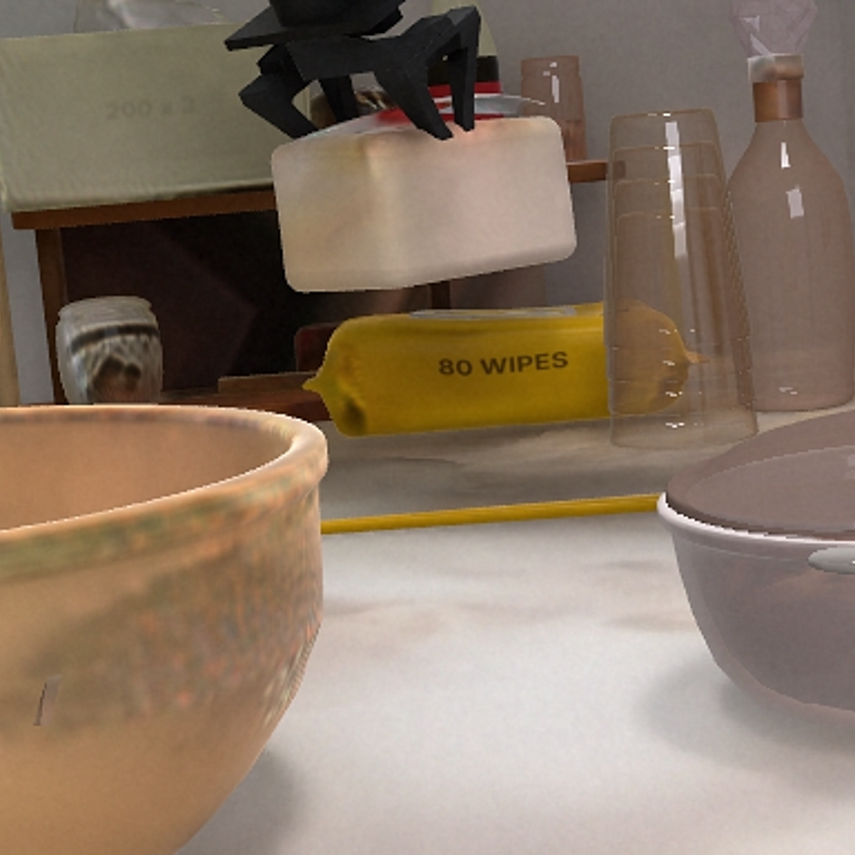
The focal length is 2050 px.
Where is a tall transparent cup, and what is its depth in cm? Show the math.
Pixel: (666, 199)
Edge pixels: (659, 111), (678, 347)
Apparent size = sqrt((678 - 659)**2 + (347 - 111)**2) = 237 px
Actual size ~ 12.0 cm
Depth = focal length * actual size / apparent size = 2050 * 12.0 / 237 = 103.8 cm
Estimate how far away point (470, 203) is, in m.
1.045
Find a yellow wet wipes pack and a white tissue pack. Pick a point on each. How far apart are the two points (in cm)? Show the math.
Yellow wet wipes pack: at (506, 364), depth ~ 115.3 cm
White tissue pack: at (475, 183), depth ~ 104.8 cm
Gap in the image plane ~ 9.0 cm
Depth gap = 115.3 - 104.8 = 10.5 cm
Straight-line distance = sqrt(gap in the image plane**2 + depth gap**2) = sqrt(9.0**2 + 10.5**2) = 13.8 cm
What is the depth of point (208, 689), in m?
0.463
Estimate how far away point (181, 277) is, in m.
1.371
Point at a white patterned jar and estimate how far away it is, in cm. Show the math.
Pixel: (96, 364)
Edge pixels: (57, 350), (162, 350)
Apparent size = 162 - 57 = 105 px
Actual size ~ 6.5 cm
Depth = focal length * actual size / apparent size = 2050 * 6.5 / 105 = 126.9 cm
